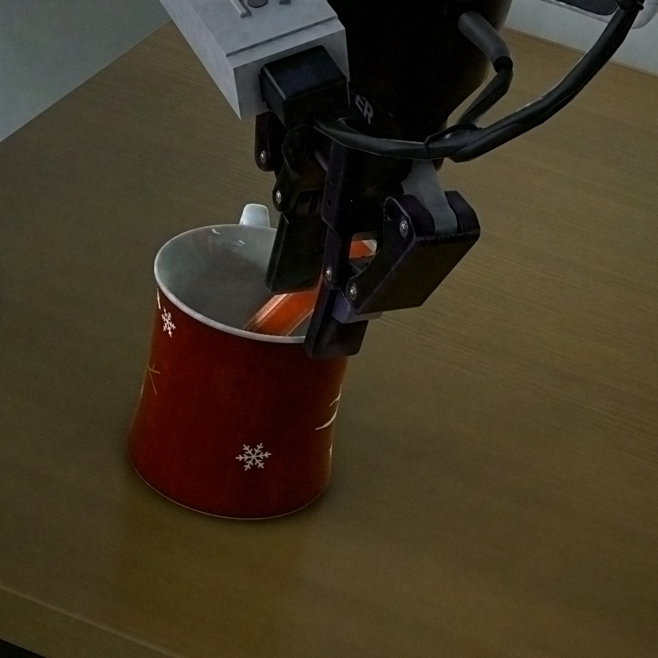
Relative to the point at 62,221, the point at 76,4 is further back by 19.7 in.
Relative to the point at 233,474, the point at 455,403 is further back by 4.9 in.
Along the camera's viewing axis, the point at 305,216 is 27.5 in out.
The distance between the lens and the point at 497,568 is 30.0 in.
